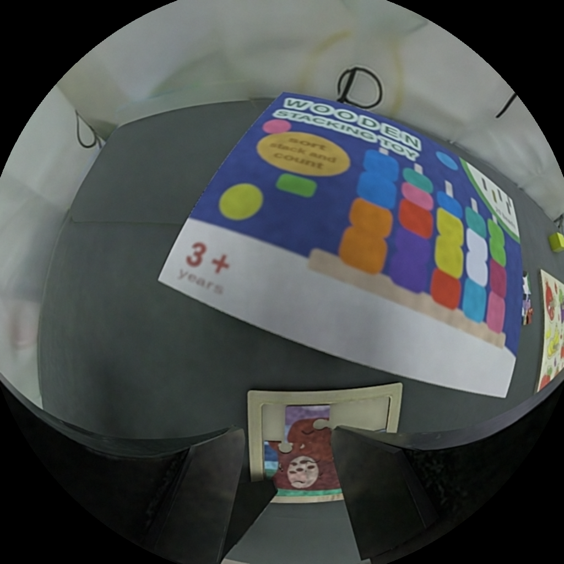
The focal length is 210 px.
Based on this photo, what's the distance between the stacking toy box @ column 412, row 260 and the spot at pixel column 486, row 271, in inches?
Roughly 2.4in.

Based on this photo, what's the distance between the spot at pixel column 482, row 291 and the spot at pixel column 462, row 312, in inches?
Roughly 0.9in.

Based on this photo, what's the distance between the spot at pixel column 322, row 303 and the spot at pixel column 402, row 361, in inches?
Roughly 1.8in.

Based on this photo, what's the distance between the spot at pixel column 90, row 245 and the spot at pixel column 471, row 240, in inches?
Roughly 13.3in.

Find how much deeper the spot at pixel column 90, row 245 is than the stacking toy box @ column 412, row 260 in this image. (in inches)
Roughly 3.0in.

Range to the spot at pixel column 482, row 291, in inches?
Roughly 3.1in.

Distance of the spot at pixel column 486, row 271 from the lens, in inches?
Roughly 3.2in.

Check whether the distance from the camera to the spot at pixel column 322, row 303 is below 1in. (Y/N)
N.

